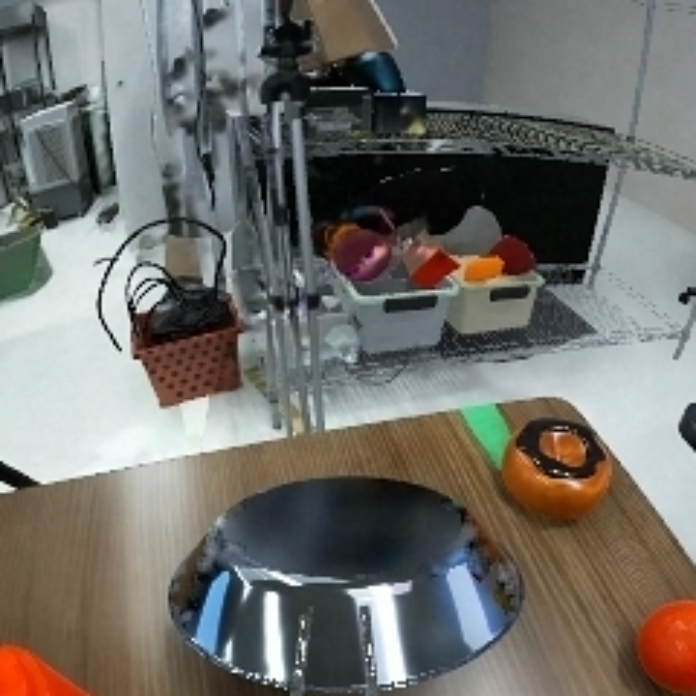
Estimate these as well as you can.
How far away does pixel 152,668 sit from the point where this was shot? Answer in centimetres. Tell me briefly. 17.5 centimetres, roughly.
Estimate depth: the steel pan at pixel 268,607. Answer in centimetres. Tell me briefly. 13.4 centimetres or so.
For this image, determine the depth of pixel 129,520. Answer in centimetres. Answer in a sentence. That's 24.3 centimetres.
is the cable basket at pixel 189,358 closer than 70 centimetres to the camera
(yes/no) no
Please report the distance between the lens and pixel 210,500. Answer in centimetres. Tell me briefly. About 25.5 centimetres.
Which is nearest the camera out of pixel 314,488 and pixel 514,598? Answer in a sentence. That would be pixel 514,598.
